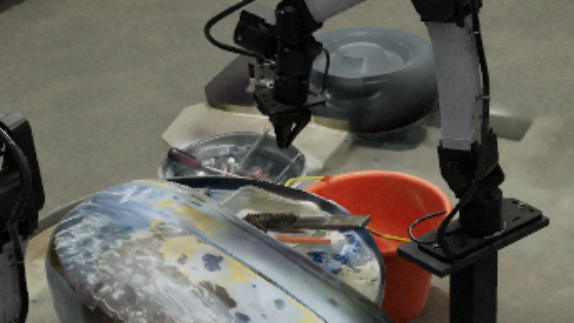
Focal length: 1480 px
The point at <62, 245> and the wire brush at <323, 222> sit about 0.42 metres from each other.
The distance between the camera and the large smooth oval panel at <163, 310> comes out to 1.88 metres.
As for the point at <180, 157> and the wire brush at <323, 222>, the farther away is the point at <180, 157>.
